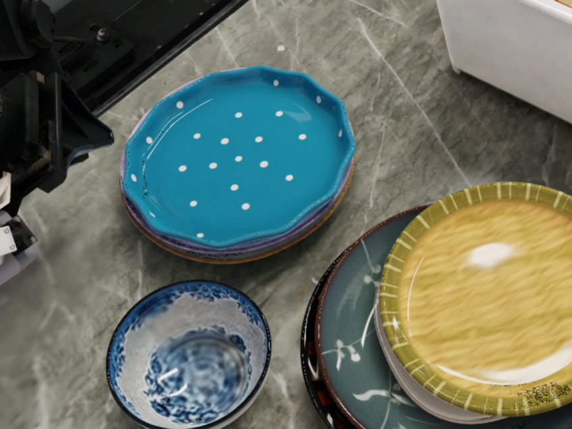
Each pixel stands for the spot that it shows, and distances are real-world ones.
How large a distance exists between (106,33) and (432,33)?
318mm

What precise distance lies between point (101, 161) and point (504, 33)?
37.6cm

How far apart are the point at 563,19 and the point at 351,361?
0.288m

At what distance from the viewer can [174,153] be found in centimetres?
82.9

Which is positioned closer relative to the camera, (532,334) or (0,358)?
(532,334)

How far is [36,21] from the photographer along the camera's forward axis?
2.628 ft

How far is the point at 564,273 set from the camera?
2.222ft

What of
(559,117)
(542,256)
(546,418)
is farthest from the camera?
(559,117)

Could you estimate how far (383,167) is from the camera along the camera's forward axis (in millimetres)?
831

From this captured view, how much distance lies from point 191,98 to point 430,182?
0.747ft

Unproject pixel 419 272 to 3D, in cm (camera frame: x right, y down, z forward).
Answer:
(9.9, 4.3, 70.5)

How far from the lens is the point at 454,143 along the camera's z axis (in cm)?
83.6

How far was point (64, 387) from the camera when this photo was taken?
0.749m

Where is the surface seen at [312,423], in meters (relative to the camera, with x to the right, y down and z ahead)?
(0.020, 0.155, 0.705)

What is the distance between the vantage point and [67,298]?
79.6 cm

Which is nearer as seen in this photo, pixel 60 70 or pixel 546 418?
pixel 546 418

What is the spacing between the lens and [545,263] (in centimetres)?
68.5
